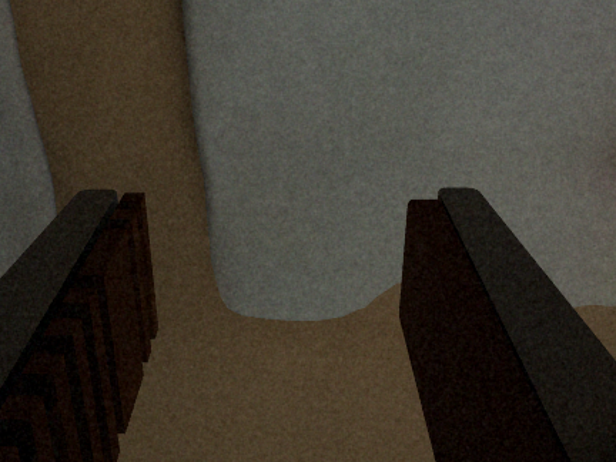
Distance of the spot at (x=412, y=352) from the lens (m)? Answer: 0.065 m.
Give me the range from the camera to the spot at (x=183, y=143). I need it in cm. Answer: 17.9 cm.
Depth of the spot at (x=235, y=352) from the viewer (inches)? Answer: 8.3 in.
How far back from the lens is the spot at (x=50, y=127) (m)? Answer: 0.177 m.
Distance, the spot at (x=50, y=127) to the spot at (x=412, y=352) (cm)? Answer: 14.2 cm.
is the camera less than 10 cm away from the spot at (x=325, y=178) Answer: No.
